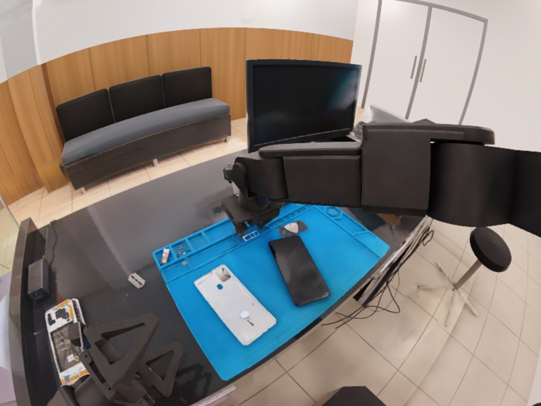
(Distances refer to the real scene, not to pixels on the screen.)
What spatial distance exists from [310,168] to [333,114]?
578mm

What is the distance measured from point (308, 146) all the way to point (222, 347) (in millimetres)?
336

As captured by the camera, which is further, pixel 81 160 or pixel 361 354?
pixel 81 160

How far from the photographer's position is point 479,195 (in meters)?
0.179

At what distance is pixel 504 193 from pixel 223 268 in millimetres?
469

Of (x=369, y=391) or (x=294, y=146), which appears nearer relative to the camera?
(x=294, y=146)

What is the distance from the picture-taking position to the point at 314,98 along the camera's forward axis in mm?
702

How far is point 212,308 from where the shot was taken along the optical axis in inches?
15.40

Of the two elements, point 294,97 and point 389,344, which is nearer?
point 294,97

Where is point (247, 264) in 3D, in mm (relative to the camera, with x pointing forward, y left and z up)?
(471, 46, -124)

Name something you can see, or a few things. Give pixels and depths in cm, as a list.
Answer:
- white phone back cover (260, 317): 38.2 cm
- black smartphone (303, 282): 43.6 cm
- stool (501, 258): 81.0 cm
- black power adapter (38, 291): 31.8 cm
- blue silicone repair mat (357, 247): 51.7 cm
- black computer monitor (320, 86): 68.7 cm

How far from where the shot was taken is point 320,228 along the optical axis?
0.560 meters

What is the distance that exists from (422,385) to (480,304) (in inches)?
30.99

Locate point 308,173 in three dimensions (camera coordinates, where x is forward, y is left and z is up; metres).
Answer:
(0.297, -0.047, 0.038)

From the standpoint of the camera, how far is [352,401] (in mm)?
614

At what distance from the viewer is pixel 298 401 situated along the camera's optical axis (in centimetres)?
78.7

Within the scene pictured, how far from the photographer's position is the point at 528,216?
14.7 centimetres

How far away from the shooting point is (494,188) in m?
0.173
